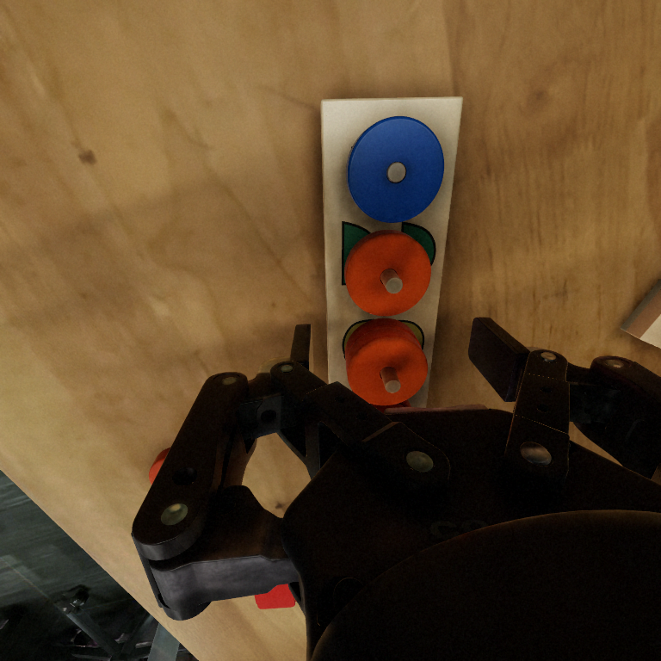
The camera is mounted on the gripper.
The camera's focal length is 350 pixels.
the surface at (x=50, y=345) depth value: 17.9 cm
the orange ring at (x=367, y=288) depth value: 14.9 cm
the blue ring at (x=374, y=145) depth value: 12.6 cm
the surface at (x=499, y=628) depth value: 3.3 cm
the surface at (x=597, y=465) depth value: 8.0 cm
